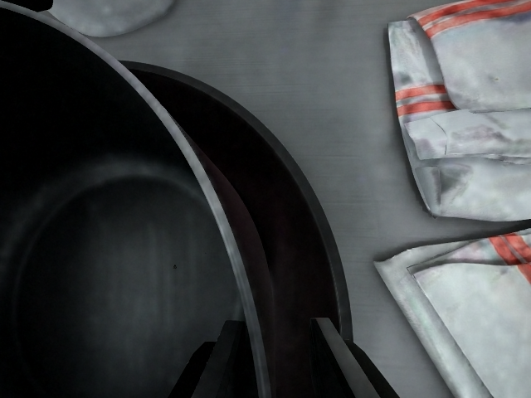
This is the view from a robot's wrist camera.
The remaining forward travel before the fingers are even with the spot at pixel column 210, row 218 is seven centimetres.
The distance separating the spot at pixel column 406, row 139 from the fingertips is seventeen centimetres.
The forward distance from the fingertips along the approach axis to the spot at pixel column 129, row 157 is seven centimetres.
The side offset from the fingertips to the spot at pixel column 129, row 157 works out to twelve centimetres left.
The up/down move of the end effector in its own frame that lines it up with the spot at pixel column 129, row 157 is ten centimetres up.
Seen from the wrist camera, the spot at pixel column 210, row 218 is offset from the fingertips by five centimetres left.
